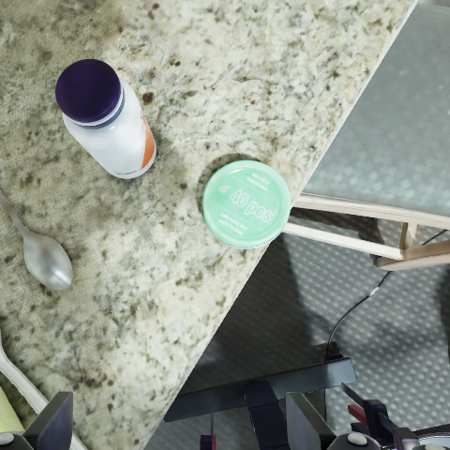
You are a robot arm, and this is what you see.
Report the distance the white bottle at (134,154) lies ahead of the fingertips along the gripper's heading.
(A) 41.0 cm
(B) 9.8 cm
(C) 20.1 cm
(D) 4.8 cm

B

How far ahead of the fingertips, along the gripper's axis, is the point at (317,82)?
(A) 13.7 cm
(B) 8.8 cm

A

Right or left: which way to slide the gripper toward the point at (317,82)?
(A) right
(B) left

A

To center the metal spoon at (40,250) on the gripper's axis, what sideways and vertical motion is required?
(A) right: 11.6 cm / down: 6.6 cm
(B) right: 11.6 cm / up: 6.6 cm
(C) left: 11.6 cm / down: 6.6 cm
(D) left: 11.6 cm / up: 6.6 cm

D

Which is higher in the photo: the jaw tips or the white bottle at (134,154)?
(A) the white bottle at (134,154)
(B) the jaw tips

A

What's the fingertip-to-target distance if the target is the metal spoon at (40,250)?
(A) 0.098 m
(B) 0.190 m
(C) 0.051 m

B

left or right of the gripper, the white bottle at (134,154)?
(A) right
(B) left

B

